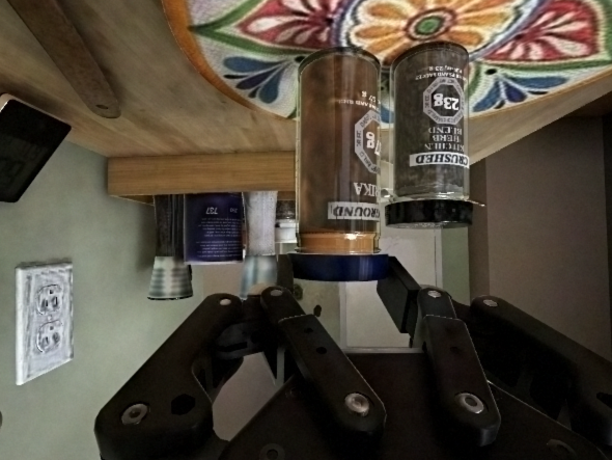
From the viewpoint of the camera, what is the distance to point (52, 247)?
349 millimetres

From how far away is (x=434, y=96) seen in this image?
7.35 inches

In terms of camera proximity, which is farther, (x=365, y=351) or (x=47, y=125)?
(x=47, y=125)

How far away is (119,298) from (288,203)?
29.2 cm

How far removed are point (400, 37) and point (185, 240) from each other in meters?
0.370

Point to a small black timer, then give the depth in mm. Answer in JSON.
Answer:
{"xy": [7, 137], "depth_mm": 248}

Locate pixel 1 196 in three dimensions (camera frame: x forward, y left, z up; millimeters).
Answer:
(275, 266, 29)

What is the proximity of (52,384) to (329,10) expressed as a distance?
44.0 cm

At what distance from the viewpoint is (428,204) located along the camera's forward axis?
0.181m

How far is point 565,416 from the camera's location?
8.8 cm

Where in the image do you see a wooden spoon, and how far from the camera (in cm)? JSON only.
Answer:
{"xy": [73, 55], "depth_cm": 18.8}

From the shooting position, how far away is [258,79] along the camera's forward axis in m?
0.212

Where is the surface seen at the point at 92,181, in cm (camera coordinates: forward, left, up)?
(41.7, 28.1, 6.3)

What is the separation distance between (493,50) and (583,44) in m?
0.045

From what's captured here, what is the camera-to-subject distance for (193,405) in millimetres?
74

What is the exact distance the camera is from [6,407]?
0.953ft

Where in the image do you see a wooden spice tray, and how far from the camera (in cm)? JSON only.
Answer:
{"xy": [249, 178], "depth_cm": 42.5}

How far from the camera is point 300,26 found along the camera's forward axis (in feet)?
0.573

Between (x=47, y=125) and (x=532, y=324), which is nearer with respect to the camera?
(x=532, y=324)

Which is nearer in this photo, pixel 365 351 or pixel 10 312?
pixel 365 351

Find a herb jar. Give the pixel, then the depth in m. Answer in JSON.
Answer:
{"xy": [443, 99], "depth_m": 0.186}
